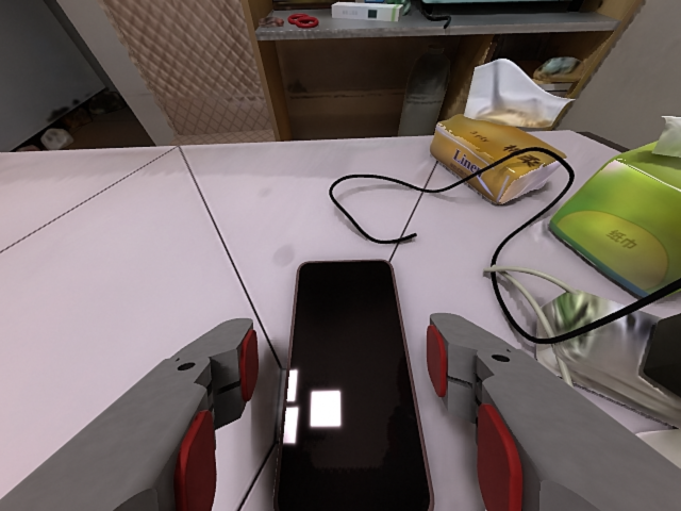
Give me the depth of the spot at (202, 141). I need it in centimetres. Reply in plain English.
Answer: The spot at (202, 141) is at a depth of 92 cm.
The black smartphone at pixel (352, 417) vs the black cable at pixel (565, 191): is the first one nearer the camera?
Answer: yes
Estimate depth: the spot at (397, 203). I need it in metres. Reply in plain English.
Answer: The spot at (397, 203) appears at a camera distance of 0.28 m.
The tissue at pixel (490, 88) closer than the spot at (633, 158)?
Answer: no
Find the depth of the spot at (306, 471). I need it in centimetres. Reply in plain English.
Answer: Along the camera's viewing axis, the spot at (306, 471) is 13 cm out.
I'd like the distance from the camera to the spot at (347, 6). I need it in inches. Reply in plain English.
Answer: From where the picture was taken, the spot at (347, 6) is about 23 in away.
